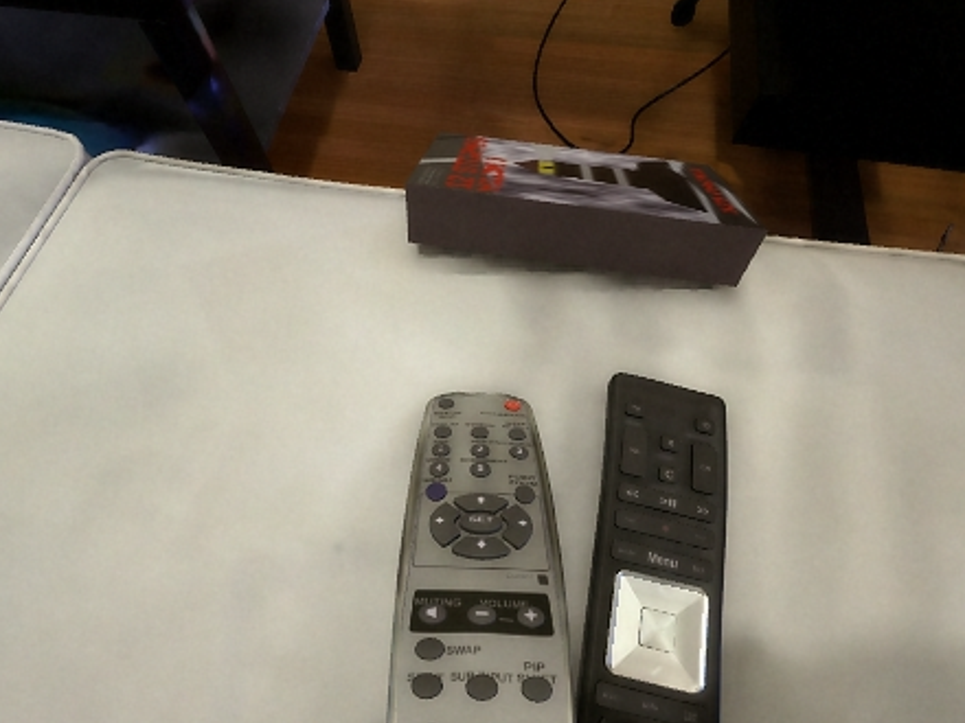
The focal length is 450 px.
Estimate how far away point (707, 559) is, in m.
0.161
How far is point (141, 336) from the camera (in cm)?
23.2
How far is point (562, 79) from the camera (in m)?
1.048
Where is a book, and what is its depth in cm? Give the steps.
Position in the image: (634, 196)
Edges: (406, 183), (767, 232)
Apparent span = √((767 − 406)² + (232 − 183)²) = 364 px
Actual span ≈ 17.0 cm
Depth = focal length × actual span / apparent span = 450 × 17.0 / 364 = 21.0 cm
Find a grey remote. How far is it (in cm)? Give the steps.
Position in the image: (507, 616)
Edges: (390, 661), (572, 661)
Apparent span = 572 − 390 = 182 px
Actual span ≈ 4.2 cm
Depth = focal length × actual span / apparent span = 450 × 4.2 / 182 = 10.4 cm
